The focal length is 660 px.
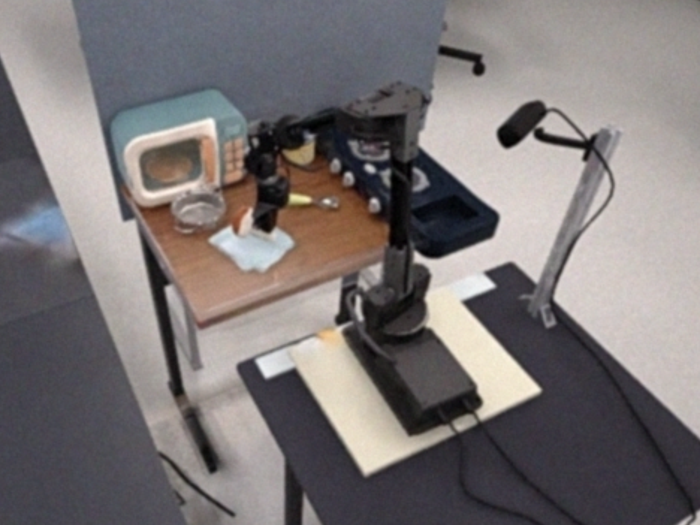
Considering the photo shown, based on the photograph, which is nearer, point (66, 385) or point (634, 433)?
point (66, 385)

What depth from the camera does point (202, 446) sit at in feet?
5.187

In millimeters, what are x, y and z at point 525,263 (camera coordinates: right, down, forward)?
(562, 9, 2193)

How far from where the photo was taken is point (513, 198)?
8.006ft

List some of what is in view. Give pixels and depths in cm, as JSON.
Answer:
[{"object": "silver metal pot", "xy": [196, 204], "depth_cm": 123.4}]

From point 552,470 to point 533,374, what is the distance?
15.9 centimetres

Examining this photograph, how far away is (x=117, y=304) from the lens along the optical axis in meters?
1.932

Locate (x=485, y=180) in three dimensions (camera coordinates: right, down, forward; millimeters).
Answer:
(493, -300, 2508)

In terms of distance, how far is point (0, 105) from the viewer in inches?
53.20

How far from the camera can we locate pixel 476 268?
216.1cm

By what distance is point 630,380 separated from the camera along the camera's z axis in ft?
3.349

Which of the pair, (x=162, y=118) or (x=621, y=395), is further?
(x=162, y=118)

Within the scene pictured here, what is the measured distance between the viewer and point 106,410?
840 millimetres

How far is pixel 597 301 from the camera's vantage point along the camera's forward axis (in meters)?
2.093

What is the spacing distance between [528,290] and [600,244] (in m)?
1.266

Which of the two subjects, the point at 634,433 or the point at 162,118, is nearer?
the point at 634,433

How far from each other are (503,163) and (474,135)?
0.671ft

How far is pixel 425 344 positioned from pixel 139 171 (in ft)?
1.968
